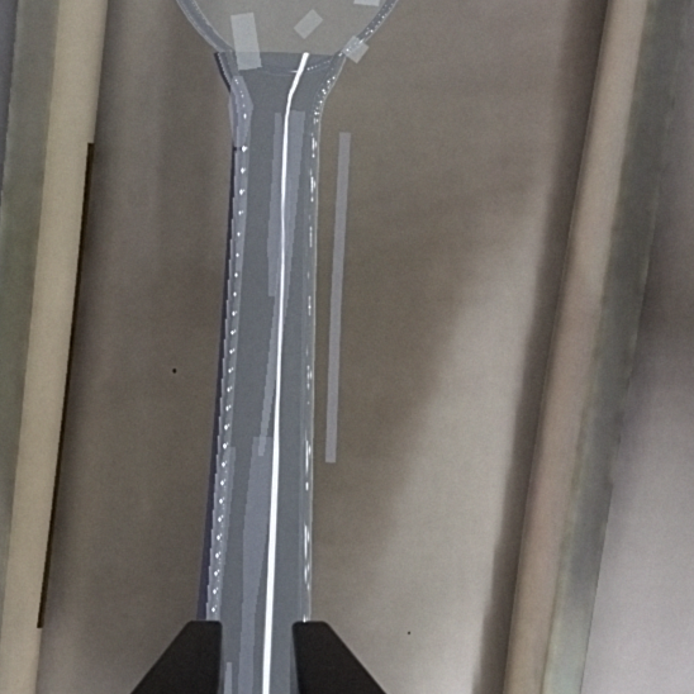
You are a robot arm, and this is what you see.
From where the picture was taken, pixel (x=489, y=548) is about 18.9 cm away.
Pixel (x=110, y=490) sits 18.5 cm from the camera.
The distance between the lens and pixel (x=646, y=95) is 15.8 cm.
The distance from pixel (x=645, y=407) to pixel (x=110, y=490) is 8.8 cm.
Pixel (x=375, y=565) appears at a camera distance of 18.8 cm.
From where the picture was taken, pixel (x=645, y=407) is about 18.8 cm away.
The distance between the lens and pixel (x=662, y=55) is 15.8 cm.
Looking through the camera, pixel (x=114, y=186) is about 18.0 cm away.
